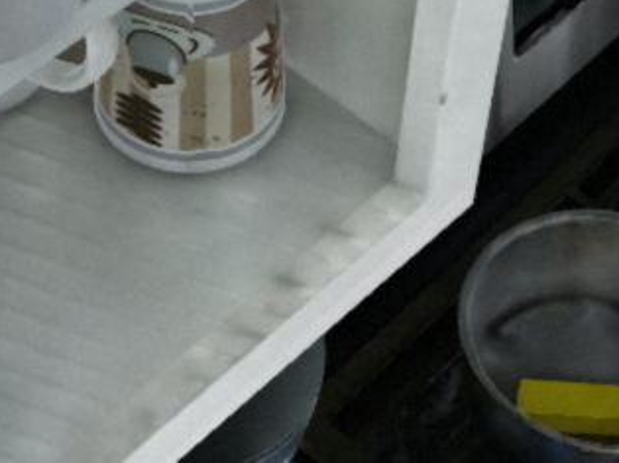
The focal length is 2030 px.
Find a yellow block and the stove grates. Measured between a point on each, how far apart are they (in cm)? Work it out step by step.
Yellow block: at (582, 401), depth ≈ 136.9 cm
Stove grates: at (541, 197), depth ≈ 152.7 cm
Gap in the image plane ≈ 12.9 cm
Depth gap = 152.7 - 136.9 = 15.8 cm
Straight-line distance = √(gap in the image plane² + depth gap²) = √(12.9² + 15.8²) = 20.4 cm
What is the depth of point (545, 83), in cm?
146.7
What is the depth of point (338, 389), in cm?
141.0
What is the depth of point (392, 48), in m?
0.89
